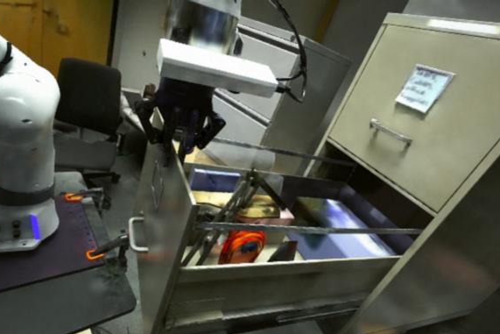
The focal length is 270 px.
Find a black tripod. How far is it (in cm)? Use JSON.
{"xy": [255, 181], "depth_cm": 68.0}
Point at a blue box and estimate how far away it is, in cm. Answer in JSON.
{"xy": [199, 183], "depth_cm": 67.9}
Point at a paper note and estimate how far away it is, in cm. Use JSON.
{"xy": [427, 93], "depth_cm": 56.5}
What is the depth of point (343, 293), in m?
0.617
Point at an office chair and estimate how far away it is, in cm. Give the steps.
Position in the image: (95, 112)
Endpoints: (60, 121), (129, 126)
Size in pixels = sqrt((129 - 60)^2 + (126 - 121)^2) = 69 px
Physical size: about 51.0 cm
Depth = focal length * physical size / size in pixels = 270 * 51.0 / 69 = 199.6 cm
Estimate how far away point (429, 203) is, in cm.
54.4
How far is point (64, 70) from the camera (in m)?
1.875
